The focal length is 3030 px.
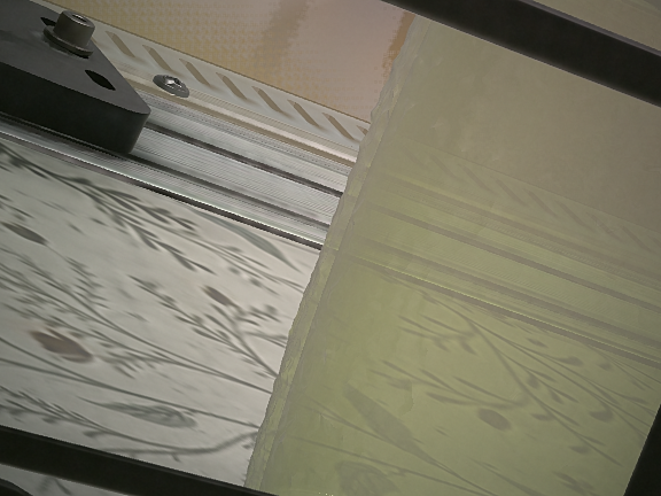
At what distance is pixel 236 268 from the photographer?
627 millimetres

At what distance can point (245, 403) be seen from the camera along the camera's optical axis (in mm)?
545

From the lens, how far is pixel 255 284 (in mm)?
623

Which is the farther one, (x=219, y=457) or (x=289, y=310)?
(x=289, y=310)

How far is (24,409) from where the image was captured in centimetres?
48.8

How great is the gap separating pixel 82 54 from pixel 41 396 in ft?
0.66

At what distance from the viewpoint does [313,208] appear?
0.71 meters

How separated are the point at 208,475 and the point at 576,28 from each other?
0.714 feet

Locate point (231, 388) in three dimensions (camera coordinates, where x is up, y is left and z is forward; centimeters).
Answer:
(-2.5, 1.8, 54.9)

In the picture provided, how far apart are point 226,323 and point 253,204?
0.366 feet

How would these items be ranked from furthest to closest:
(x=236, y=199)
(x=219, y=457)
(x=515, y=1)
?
1. (x=236, y=199)
2. (x=219, y=457)
3. (x=515, y=1)

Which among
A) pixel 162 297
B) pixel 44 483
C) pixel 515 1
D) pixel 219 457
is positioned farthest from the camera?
pixel 162 297

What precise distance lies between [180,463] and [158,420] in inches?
0.65

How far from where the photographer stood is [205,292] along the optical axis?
1.968ft

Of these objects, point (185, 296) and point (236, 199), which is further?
point (236, 199)

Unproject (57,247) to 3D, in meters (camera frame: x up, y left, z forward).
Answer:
(0.000, 0.052, 0.580)

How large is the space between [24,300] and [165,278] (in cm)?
5.9

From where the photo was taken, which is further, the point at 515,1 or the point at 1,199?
the point at 1,199

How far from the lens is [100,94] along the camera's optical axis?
66.3 centimetres

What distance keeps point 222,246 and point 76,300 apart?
0.09m

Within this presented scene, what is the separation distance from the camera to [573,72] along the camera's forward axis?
0.976 ft

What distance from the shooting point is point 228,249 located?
2.093 ft

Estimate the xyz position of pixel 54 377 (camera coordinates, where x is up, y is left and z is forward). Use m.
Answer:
(-0.022, 0.046, 0.509)
